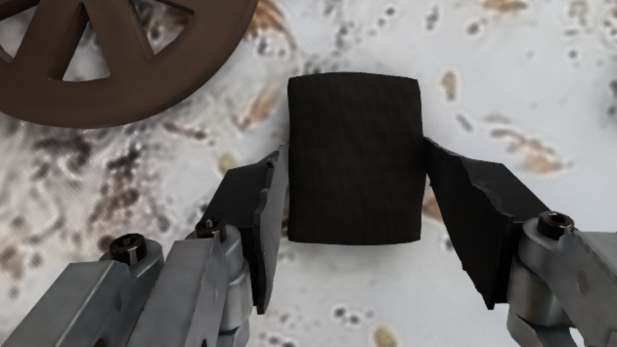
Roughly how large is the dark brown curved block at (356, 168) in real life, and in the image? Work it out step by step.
Real size ~ 5.7 cm
Edges: (356, 72), (356, 245)
Apparent size = 245 - 72 = 173 px
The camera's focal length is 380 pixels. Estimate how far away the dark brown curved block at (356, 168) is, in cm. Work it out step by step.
Depth = focal length * real size / apparent size = 380 * 5.7 / 173 = 12.5 cm
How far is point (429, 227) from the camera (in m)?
0.131
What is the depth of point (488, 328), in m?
0.127
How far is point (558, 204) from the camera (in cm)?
13.0
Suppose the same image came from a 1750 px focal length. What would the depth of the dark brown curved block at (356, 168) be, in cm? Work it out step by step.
Depth = focal length * real size / apparent size = 1750 * 5.7 / 173 = 57.7 cm
